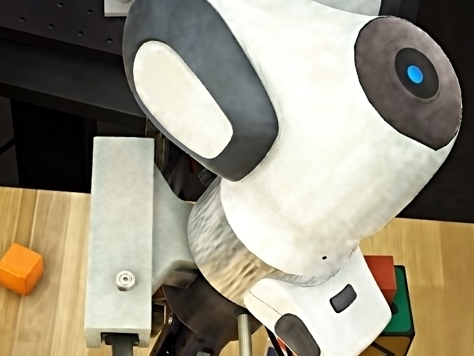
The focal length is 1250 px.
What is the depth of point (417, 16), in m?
2.143
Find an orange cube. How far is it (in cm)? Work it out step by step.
Location: (22, 264)
Opposite edges: (10, 288), (29, 249)
Size in the image = √((29 - 10)² + (288 - 249)²) = 43 px
Real size ≈ 3.5 cm
Depth = focal length · real size / size in the image = 1250 · 3.5 / 43 = 101.7 cm
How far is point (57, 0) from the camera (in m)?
1.047
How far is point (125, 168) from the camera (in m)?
0.740
